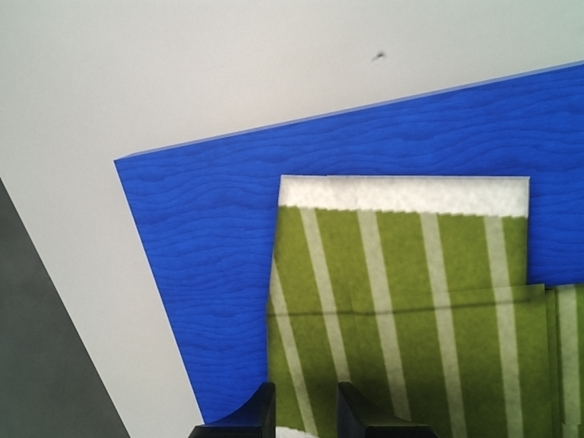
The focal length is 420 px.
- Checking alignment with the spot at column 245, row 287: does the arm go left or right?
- Left
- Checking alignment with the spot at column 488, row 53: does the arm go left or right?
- Right
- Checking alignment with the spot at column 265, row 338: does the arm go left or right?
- Left
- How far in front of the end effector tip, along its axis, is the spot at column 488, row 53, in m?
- 0.049 metres
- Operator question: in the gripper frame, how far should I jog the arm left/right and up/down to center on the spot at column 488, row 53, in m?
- 0.102 metres right, then 0.176 metres up
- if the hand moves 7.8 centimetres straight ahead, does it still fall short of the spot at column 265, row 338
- No
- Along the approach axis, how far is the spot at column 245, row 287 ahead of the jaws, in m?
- 0.029 metres
